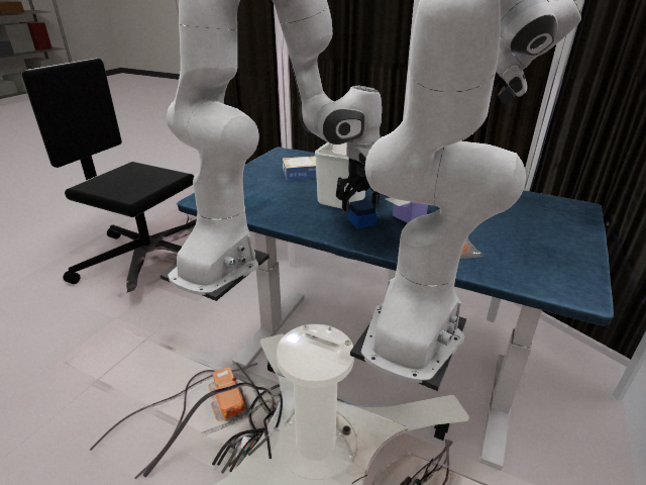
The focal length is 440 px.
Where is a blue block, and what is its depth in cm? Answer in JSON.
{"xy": [365, 211], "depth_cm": 123.3}
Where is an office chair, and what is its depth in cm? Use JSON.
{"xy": [128, 187], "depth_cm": 208.5}
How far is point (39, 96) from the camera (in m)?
1.886
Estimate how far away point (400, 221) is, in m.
1.289
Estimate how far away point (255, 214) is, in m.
1.320
